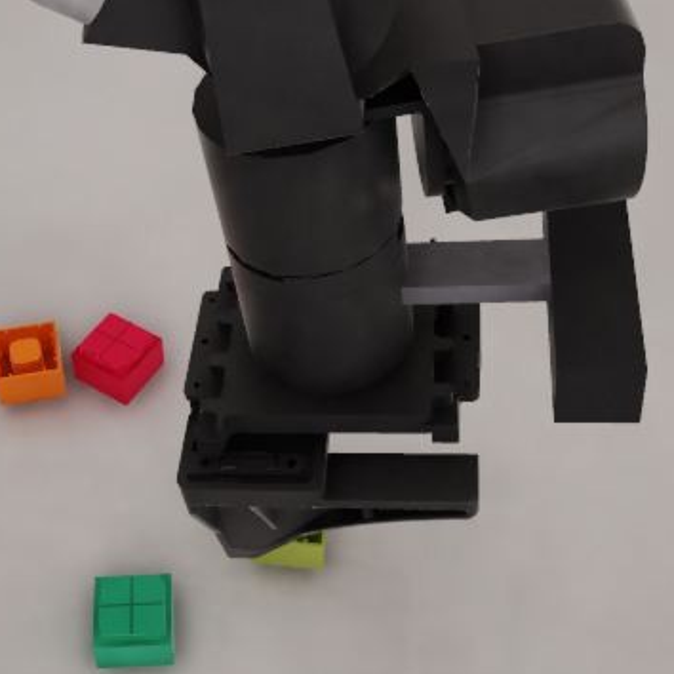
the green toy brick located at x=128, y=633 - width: 32 mm.
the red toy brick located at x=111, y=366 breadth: 39 mm.
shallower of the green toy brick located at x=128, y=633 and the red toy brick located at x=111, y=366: The green toy brick.
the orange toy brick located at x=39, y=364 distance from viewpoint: 560 mm.
